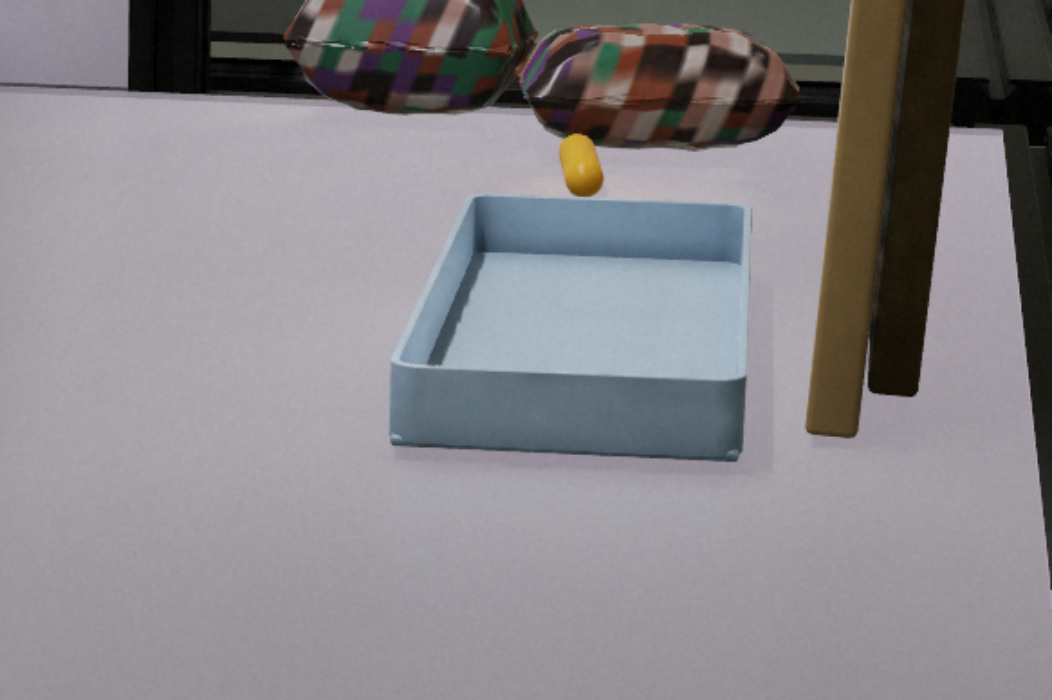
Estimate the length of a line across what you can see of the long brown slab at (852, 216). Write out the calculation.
Physical size ≈ 1.4 cm
Edge pixels: (828, 214), (882, 220)
Size in pixels = sqrt((882 - 828)^2 + (220 - 214)^2) = 54 px
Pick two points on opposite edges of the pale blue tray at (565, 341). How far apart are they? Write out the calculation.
Physical size ≈ 9.2 cm
Edge pixels: (409, 319), (748, 333)
Size in pixels = sqrt((748 - 409)^2 + (333 - 319)^2) = 339 px
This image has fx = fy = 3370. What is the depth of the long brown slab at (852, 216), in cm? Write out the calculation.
Distance from the camera = focal length * physical size / size in pixels = 3370 * 1.4 / 54 = 87.4 cm
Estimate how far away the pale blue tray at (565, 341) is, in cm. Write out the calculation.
Distance from the camera = focal length * physical size / size in pixels = 3370 * 9.2 / 339 = 91.5 cm
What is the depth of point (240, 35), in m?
1.602
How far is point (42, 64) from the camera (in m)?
1.458
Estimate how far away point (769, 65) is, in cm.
128.2
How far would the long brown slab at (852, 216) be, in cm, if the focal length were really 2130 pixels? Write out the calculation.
Distance from the camera = focal length * physical size / size in pixels = 2130 * 1.4 / 54 = 55.2 cm
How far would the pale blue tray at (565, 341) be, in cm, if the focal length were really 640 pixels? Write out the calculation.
Distance from the camera = focal length * physical size / size in pixels = 640 * 9.2 / 339 = 17.4 cm
